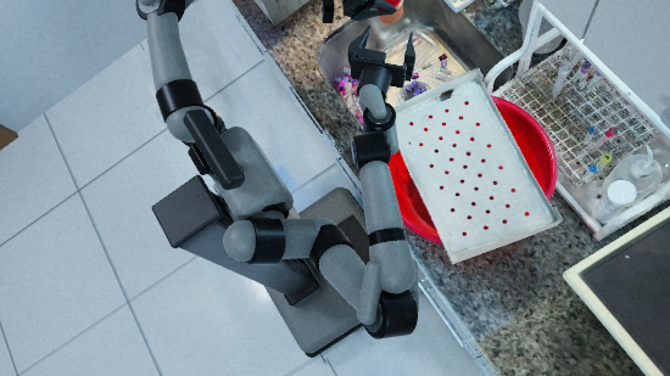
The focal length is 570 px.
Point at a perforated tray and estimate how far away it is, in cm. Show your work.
Pixel: (420, 169)
Edges: (434, 87), (508, 244)
Span in the image = sqrt((508 - 434)**2 + (244 - 87)**2) = 174 px
Real span ~ 36.5 cm
Depth = focal length * real span / span in the image = 570 * 36.5 / 174 = 119.6 cm
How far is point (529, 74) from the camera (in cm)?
127.7
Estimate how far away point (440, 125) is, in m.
1.208
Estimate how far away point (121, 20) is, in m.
2.758
